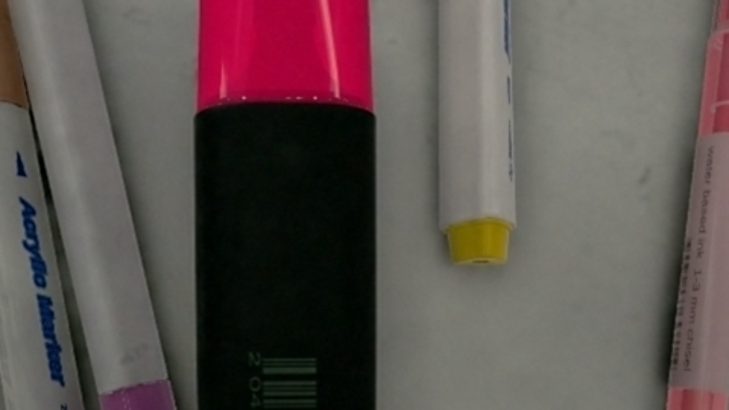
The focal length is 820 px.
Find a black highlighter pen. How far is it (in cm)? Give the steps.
Pixel: (307, 210)
Endpoints: (196, 367), (377, 365)
Apparent size = sqrt((377 - 196)**2 + (367 - 365)**2) = 181 px
Physical size ~ 2.6 cm
Distance from the camera = focal length * physical size / apparent size = 820 * 2.6 / 181 = 11.8 cm
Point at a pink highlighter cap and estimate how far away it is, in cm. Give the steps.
Pixel: (306, 22)
Endpoints: (199, 4), (369, 4)
Apparent size = 369 - 199 = 170 px
Physical size ~ 2.5 cm
Distance from the camera = focal length * physical size / apparent size = 820 * 2.5 / 170 = 12.1 cm
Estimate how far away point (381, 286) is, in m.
0.159
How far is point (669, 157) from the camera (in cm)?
16.2
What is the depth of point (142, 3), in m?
0.166
